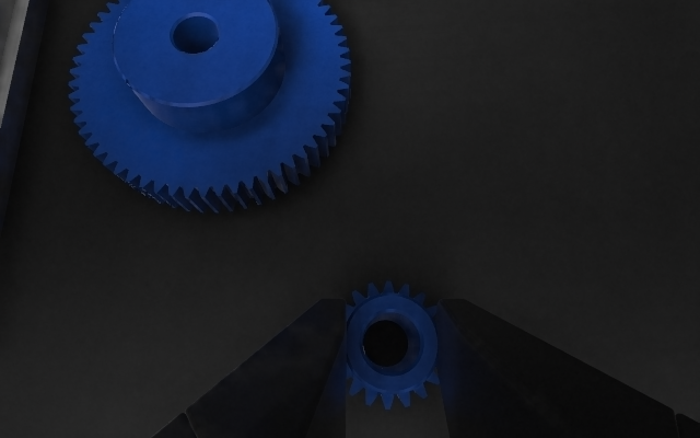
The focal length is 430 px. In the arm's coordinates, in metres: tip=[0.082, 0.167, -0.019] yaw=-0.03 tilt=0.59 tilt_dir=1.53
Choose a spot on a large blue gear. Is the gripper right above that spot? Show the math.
Large blue gear: pixel (143, 92)
Spot straight below the gripper: (374, 334)
Gap right in the picture ≈ -0.044 m
Gap up in the picture ≈ 0.044 m
Picture right, in the arm's axes = (cos(yaw), sin(yaw)) = (cos(-0.03), sin(-0.03)) = (1.000, -0.030)
Picture up, in the arm's axes = (-sin(yaw), cos(yaw)) = (0.030, 1.000)
Move = gap right * picture right + gap up * picture up = -0.044 * (1.000, -0.030) + 0.044 * (0.030, 1.000) = (-0.043, 0.045) m
New position = tip + move = (0.082, 0.167) + (-0.043, 0.045) = (0.039, 0.212) m
Distance to move = sqrt((-0.043)^2 + 0.045^2) = 0.062 m
Lined up (within 0.02 m)? 0.062 >= 0.02, so no
